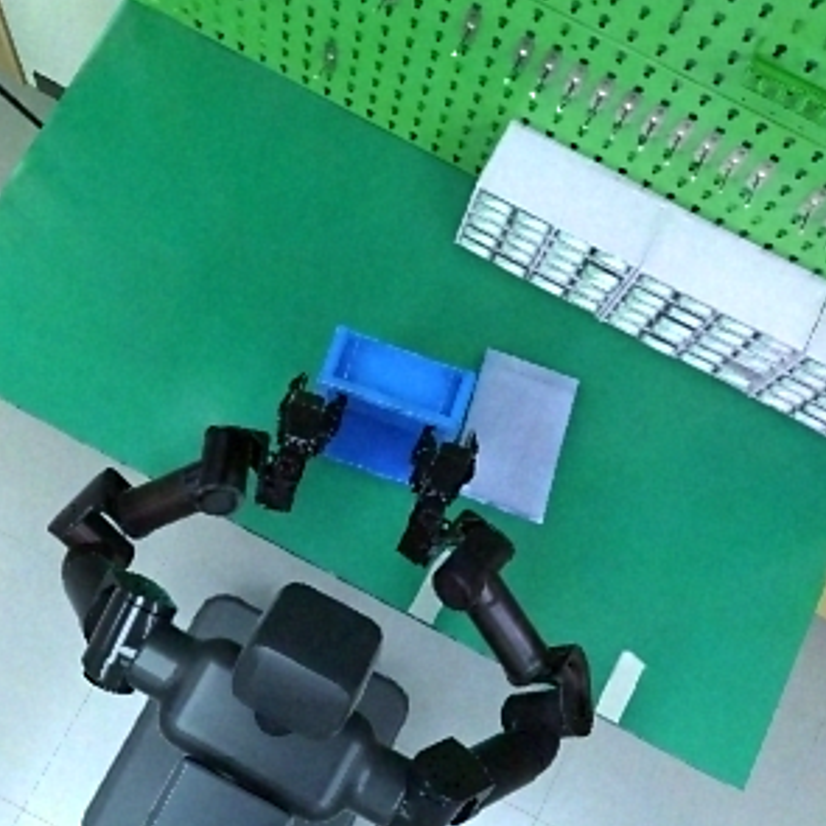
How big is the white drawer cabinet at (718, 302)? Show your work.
Real size ≈ 33.1 cm
Edge pixels: (641, 264), (805, 346)
Size in the image = √((805 - 641)² + (346 - 264)²) = 183 px
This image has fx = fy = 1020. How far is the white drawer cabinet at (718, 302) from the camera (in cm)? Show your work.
Depth = focal length × real size / size in the image = 1020 × 33.1 / 183 = 184.5 cm
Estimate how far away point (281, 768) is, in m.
1.300
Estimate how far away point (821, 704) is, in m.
2.826
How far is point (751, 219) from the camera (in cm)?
183.2
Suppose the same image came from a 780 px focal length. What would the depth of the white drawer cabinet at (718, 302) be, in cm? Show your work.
Depth = focal length × real size / size in the image = 780 × 33.1 / 183 = 141.1 cm
